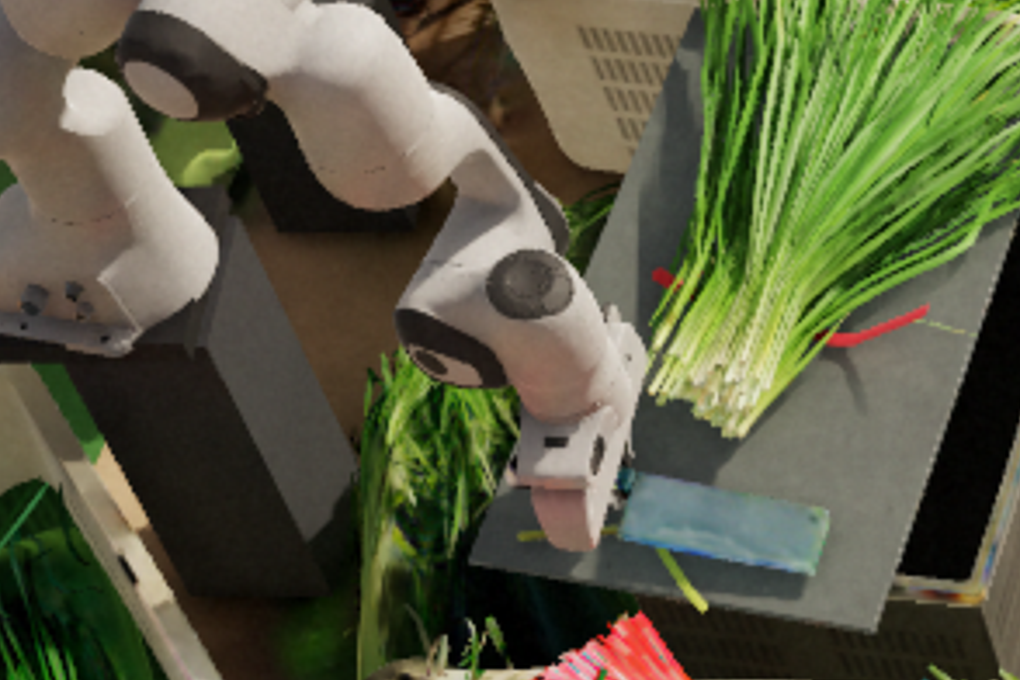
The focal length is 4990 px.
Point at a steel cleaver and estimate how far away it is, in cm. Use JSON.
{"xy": [664, 515], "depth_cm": 421.9}
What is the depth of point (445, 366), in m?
4.081
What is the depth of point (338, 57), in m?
3.830
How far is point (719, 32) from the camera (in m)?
4.514
